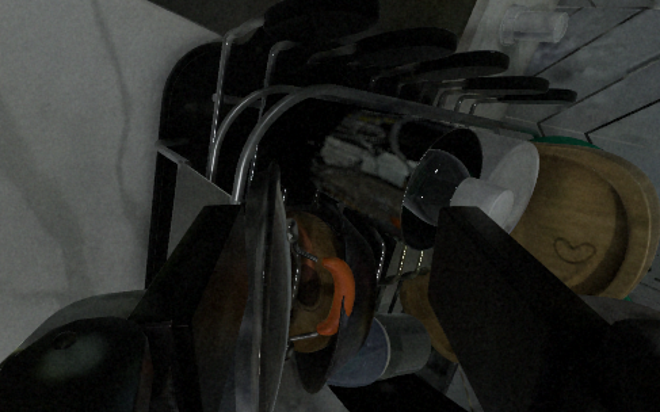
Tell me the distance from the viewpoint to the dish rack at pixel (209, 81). about 26.3 cm
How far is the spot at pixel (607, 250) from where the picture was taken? about 29.3 cm
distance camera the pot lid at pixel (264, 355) about 14.5 cm
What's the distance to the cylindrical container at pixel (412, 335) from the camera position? about 38.5 cm
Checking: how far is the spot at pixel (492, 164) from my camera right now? about 25.9 cm
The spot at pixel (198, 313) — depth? about 4.5 cm
